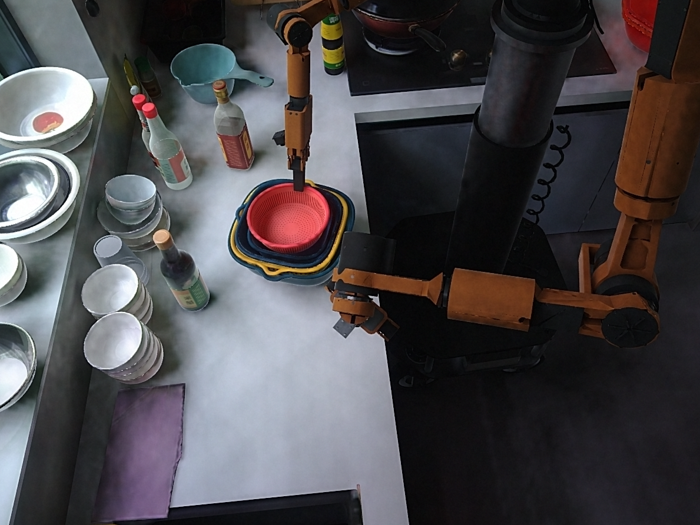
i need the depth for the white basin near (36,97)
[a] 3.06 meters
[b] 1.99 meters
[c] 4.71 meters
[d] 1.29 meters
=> d
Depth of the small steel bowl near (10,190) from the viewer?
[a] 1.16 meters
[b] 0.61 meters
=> a
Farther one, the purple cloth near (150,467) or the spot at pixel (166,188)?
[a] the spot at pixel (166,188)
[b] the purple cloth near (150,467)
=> a
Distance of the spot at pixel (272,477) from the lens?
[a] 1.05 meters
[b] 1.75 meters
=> a
